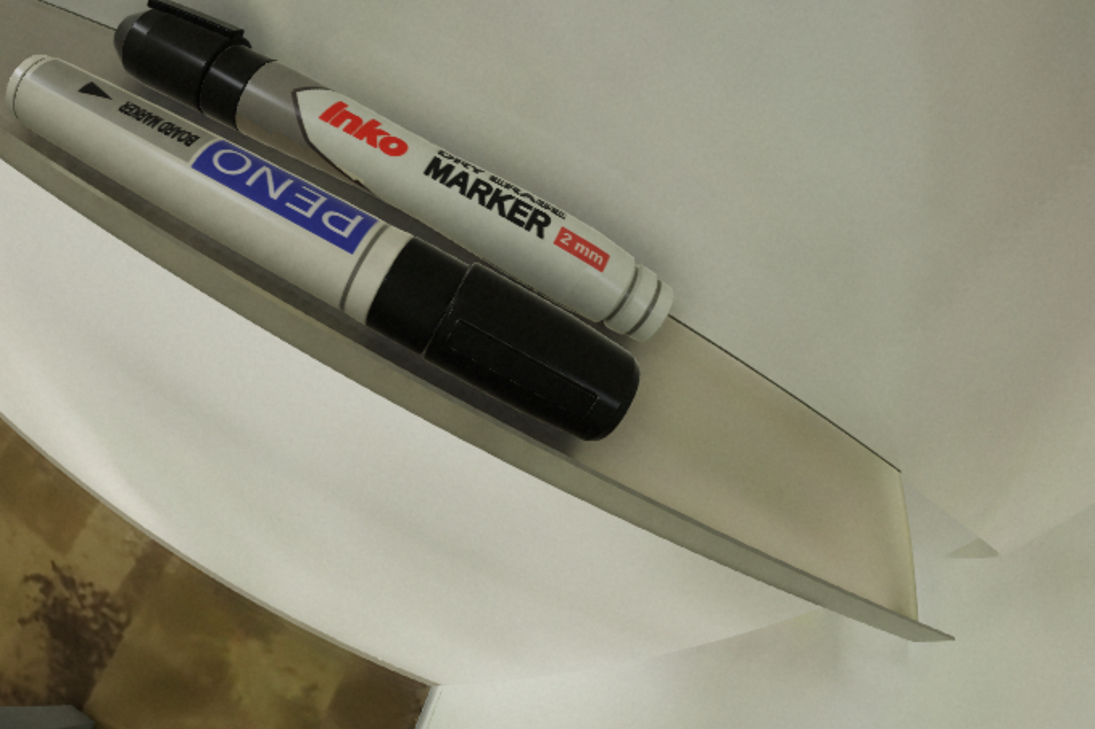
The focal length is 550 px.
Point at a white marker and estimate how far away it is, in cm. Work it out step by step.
Location: (591, 272)
Endpoints: (422, 221), (457, 157)
Span in the image = sqrt((457 - 422)**2 + (221 - 157)**2) = 73 px
Physical span ~ 1.4 cm
Depth = focal length * physical span / span in the image = 550 * 1.4 / 73 = 10.5 cm
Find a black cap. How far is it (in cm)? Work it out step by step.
Location: (506, 366)
Endpoints: (447, 309), (629, 408)
Span in the image = sqrt((629 - 447)**2 + (408 - 309)**2) = 207 px
Physical span ~ 3.1 cm
Depth = focal length * physical span / span in the image = 550 * 3.1 / 207 = 8.2 cm
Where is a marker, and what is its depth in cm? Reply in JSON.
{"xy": [413, 296], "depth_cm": 7.8}
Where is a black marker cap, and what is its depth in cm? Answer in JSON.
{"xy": [179, 34], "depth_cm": 9.1}
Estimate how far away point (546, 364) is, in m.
0.078
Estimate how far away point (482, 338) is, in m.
0.077
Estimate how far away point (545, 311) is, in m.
0.081
